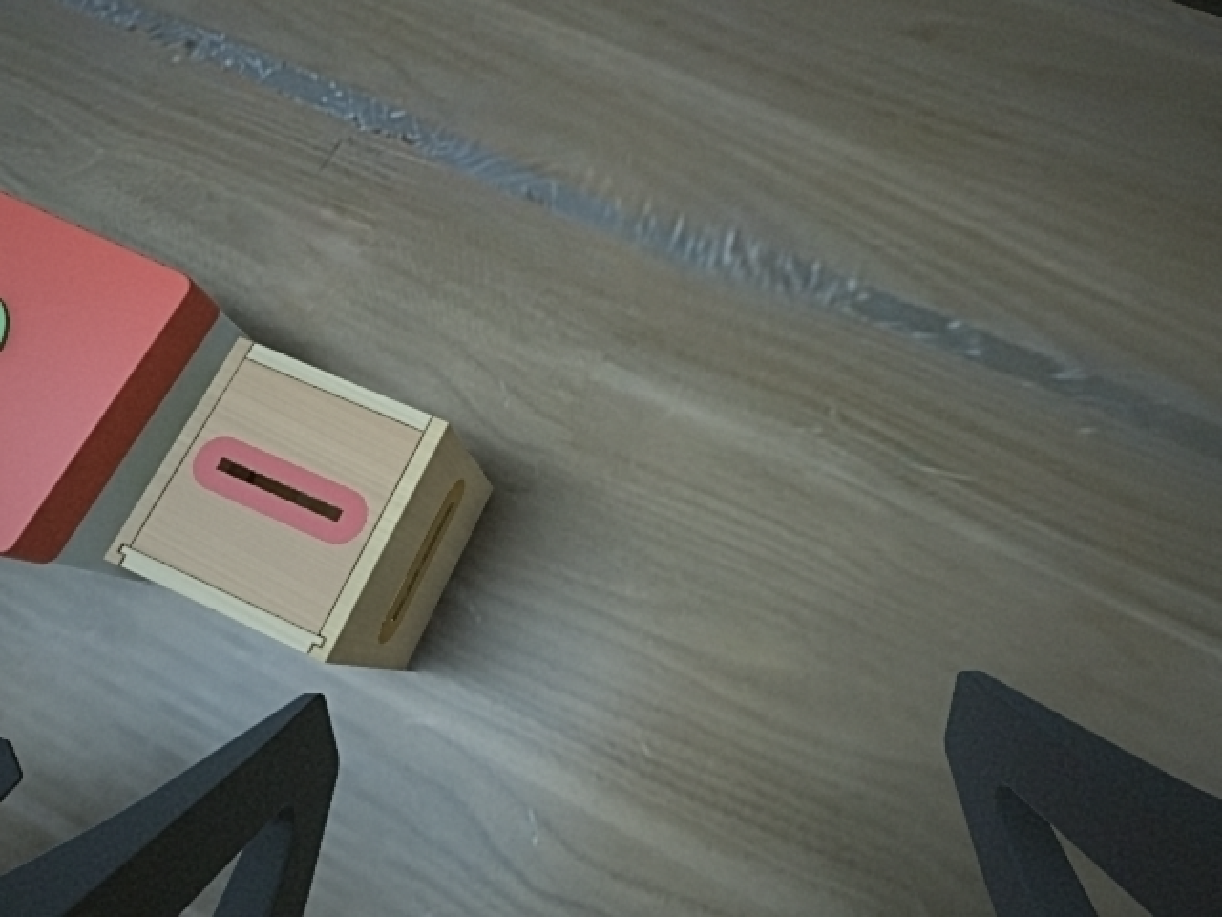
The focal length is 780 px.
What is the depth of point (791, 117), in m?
0.395
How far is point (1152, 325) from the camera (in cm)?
35.7
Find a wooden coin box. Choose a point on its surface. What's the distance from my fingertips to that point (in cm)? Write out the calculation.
Where the fingertips would meet: pixel (636, 717), depth ≈ 11.1 cm
Wooden coin box: pixel (316, 491), depth ≈ 25.4 cm
Ahead = object depth - fingertip depth = 25.4 - 11.1 = 14.3 cm
Right of the fingertips ≈ -10.0 cm
Down from the fingertips ≈ -2.6 cm
Straight-line distance = √(ahead² + right² + down²) = √(14.3² + (-10.0)² + (-2.6)²) = 17.6 cm
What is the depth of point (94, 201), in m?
0.392
